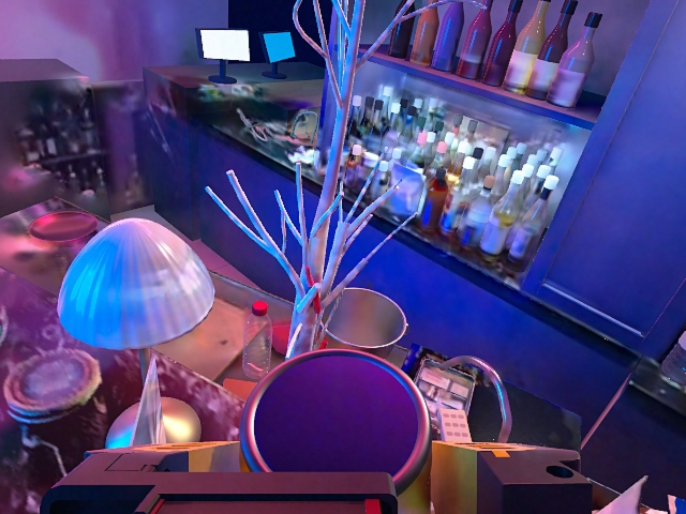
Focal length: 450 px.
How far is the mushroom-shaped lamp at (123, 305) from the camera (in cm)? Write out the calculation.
Real size ≈ 12.3 cm
Opposite edges: (88, 344), (183, 240)
Size in the image = √((183 - 88)² + (344 - 240)²) = 141 px
Distance from the camera = focal length · real size / size in the image = 450 · 12.3 / 141 = 39.3 cm
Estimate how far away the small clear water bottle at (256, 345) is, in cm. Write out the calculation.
Real size ≈ 5.8 cm
Opposite edges: (243, 345), (271, 346)
Size in the image = √((271 - 243)² + (346 - 345)²) = 28 px
Distance from the camera = focal length · real size / size in the image = 450 · 5.8 / 28 = 93.2 cm
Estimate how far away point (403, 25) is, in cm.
154.9
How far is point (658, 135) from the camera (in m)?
1.091
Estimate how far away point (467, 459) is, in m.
0.123
